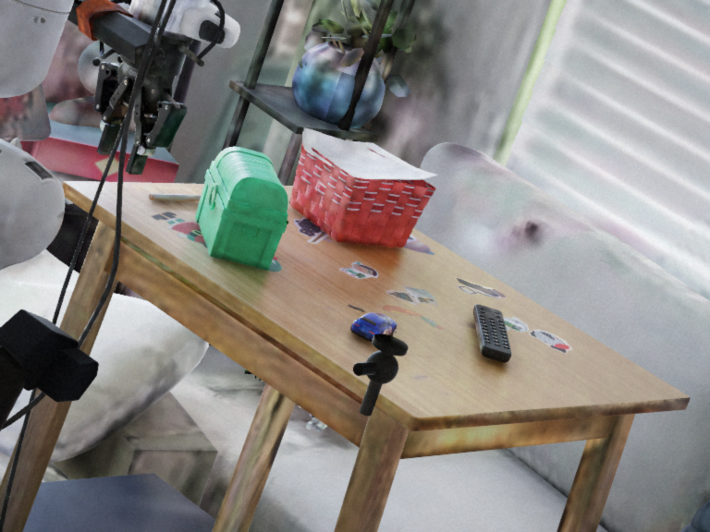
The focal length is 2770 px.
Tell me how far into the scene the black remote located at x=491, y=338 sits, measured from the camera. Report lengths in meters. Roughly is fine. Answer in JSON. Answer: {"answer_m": 3.2}
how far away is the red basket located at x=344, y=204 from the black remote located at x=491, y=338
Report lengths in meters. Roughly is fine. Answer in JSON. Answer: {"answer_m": 0.3}
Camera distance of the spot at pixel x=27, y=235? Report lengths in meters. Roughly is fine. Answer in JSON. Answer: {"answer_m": 2.6}
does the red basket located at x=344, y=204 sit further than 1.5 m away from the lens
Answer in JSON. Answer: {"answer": true}
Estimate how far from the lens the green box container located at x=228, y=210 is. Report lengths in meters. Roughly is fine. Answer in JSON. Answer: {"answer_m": 3.1}
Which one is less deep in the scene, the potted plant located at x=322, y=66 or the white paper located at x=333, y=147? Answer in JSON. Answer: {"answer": "white paper"}
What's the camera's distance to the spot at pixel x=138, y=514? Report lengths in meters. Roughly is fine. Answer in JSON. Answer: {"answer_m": 3.8}
